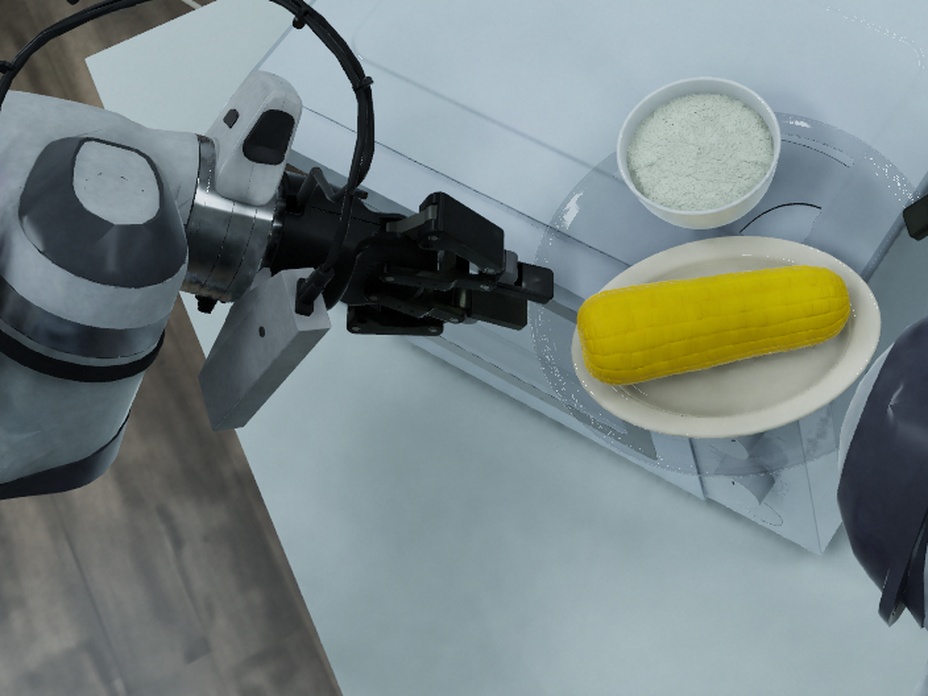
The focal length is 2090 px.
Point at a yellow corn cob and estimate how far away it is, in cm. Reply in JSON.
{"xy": [788, 307], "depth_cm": 120.3}
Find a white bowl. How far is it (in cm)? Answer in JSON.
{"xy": [701, 219], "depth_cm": 124.3}
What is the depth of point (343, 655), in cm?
145.4
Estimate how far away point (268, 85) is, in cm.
116.3
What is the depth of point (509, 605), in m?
1.461
